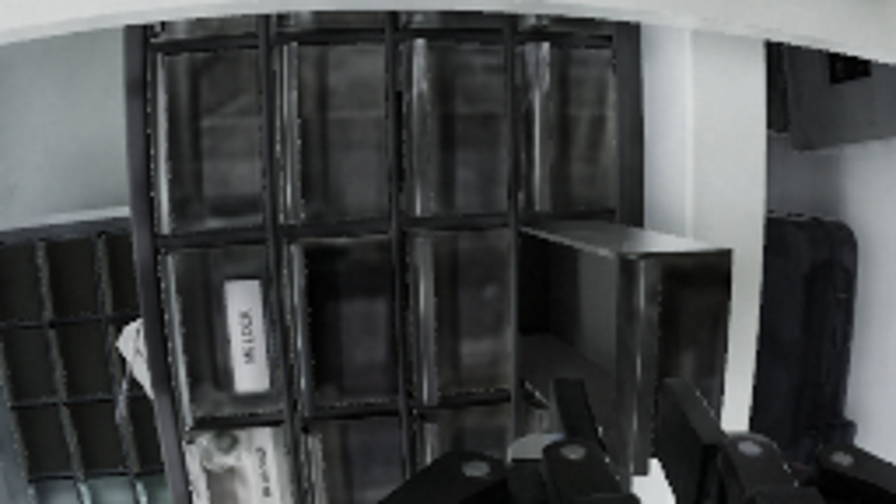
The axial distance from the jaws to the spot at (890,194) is 10.7 inches.
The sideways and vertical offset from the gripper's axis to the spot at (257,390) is 4.7 inches left and 1.1 inches down.
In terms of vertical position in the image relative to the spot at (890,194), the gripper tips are further down.
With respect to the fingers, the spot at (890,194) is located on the right.
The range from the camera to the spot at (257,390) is 9.9 inches.
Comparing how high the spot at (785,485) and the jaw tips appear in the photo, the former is lower.
